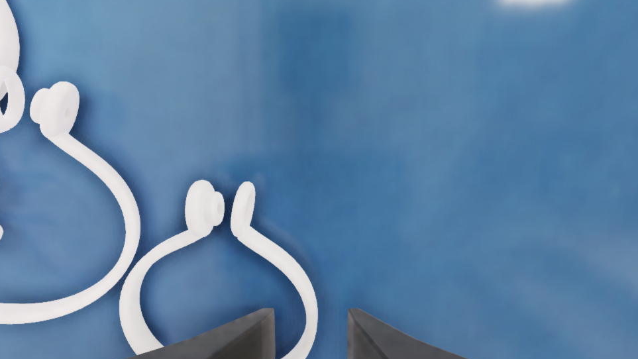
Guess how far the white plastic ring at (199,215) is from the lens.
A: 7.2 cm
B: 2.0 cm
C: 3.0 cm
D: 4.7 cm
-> A: 7.2 cm
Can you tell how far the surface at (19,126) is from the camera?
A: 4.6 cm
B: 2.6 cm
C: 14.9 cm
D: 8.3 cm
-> D: 8.3 cm
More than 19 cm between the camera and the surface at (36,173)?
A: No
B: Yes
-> A: No
